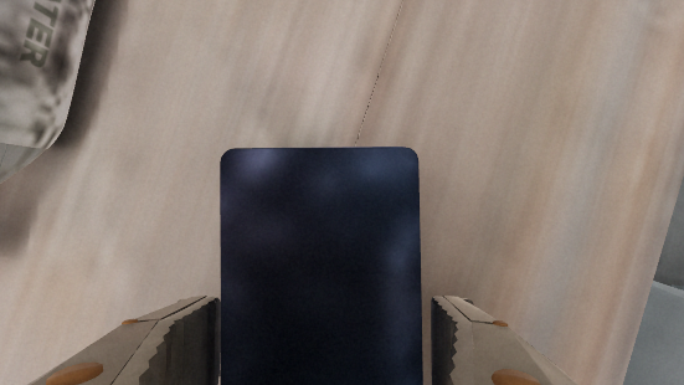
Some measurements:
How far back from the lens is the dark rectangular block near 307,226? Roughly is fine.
10 centimetres
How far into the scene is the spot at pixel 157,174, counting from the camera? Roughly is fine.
15 centimetres
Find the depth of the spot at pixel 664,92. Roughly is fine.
15 centimetres
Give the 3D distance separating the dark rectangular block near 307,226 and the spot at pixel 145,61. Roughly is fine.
12 centimetres
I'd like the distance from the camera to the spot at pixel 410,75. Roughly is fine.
15 centimetres
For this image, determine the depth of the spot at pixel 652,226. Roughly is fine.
15 centimetres
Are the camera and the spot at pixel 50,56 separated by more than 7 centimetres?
yes
